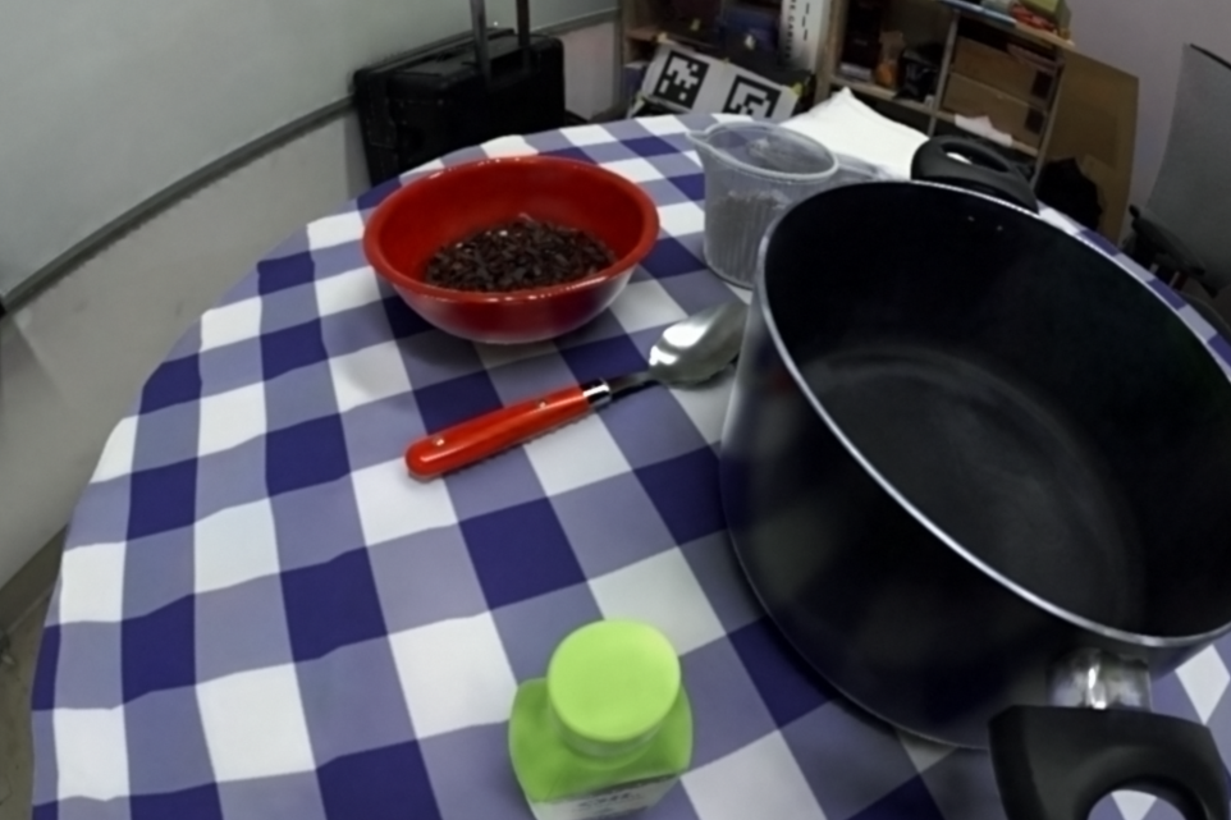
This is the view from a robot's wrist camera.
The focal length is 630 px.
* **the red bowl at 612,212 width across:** 6 inches
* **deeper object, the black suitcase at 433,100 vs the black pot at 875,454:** the black suitcase
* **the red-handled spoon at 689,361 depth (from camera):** 13 inches
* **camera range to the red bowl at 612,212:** 15 inches
